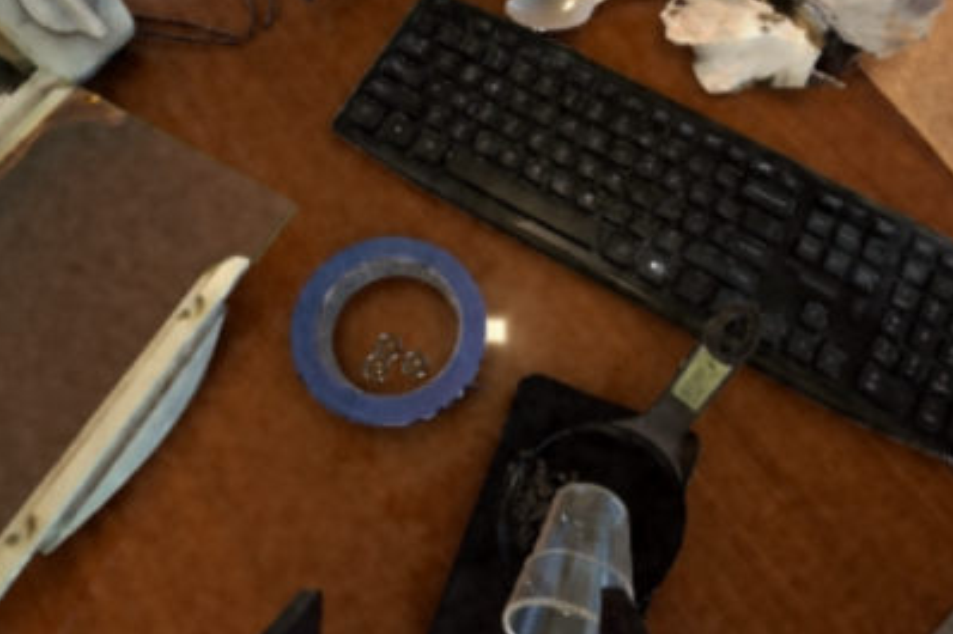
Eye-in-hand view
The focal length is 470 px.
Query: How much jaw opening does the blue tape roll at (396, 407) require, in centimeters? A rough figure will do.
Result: approx. 11cm
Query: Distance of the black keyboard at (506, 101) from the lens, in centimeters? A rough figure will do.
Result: approx. 32cm
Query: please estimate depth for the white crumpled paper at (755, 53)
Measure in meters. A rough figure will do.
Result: approx. 0.33m
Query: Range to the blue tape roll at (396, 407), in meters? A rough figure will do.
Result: approx. 0.25m
